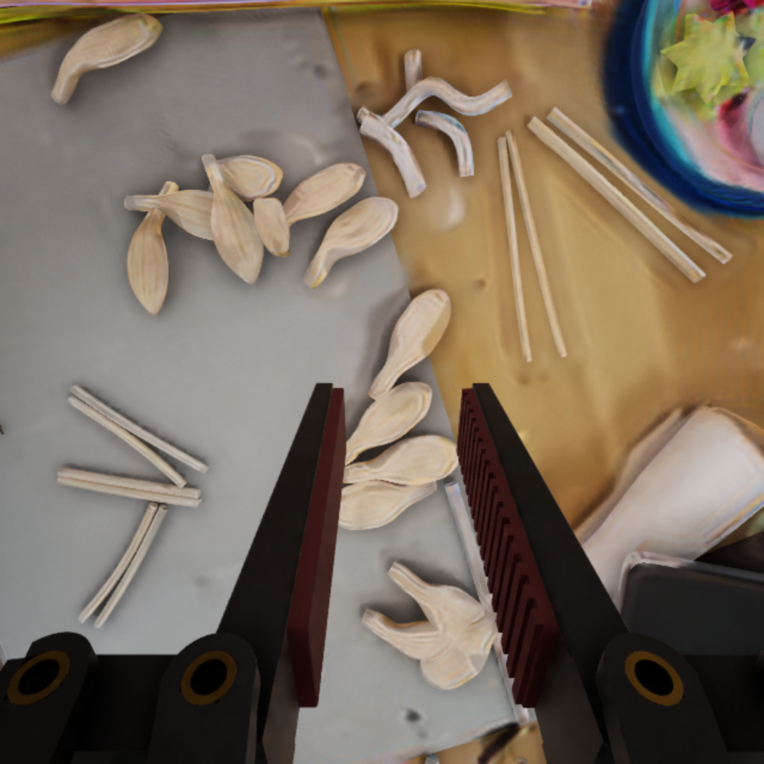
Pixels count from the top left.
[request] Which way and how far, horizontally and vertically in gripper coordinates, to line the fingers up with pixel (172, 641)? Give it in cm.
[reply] Left: 12.8 cm, down: 18.9 cm
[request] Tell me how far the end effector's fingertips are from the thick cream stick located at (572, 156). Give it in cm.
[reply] Roughly 21.3 cm
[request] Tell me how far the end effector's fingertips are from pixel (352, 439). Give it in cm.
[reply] Roughly 12.8 cm
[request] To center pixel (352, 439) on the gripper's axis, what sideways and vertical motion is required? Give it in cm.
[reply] Left: 2.2 cm, down: 7.7 cm
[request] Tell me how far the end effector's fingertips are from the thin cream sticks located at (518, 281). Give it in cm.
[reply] Roughly 16.6 cm
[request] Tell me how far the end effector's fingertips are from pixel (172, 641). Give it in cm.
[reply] Roughly 23.5 cm
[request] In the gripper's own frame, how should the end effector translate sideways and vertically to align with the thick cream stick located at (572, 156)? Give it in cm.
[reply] Right: 10.1 cm, up: 5.9 cm
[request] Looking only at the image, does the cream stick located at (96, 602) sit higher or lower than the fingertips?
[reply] Lower
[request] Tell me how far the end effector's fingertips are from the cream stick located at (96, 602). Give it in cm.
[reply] Roughly 24.1 cm
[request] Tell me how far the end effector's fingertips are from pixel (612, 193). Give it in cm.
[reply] Roughly 21.4 cm
